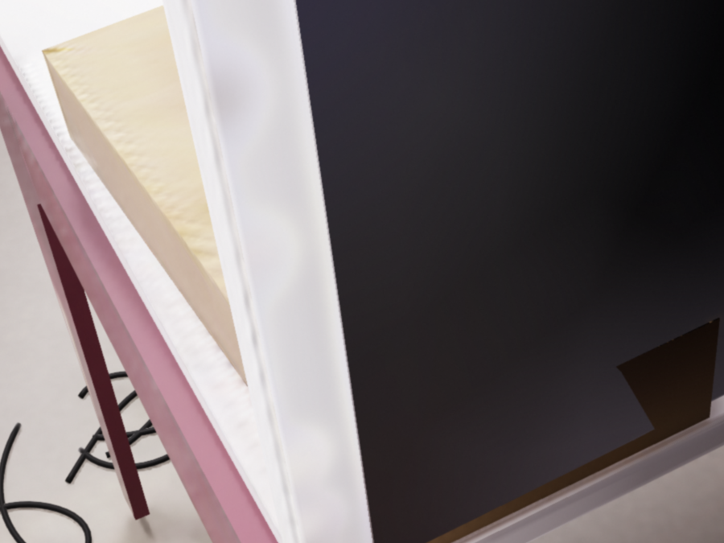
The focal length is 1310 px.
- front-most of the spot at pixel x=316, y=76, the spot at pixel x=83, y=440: The spot at pixel x=316, y=76
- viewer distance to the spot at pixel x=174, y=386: 84.9 cm
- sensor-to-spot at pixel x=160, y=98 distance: 91.4 cm
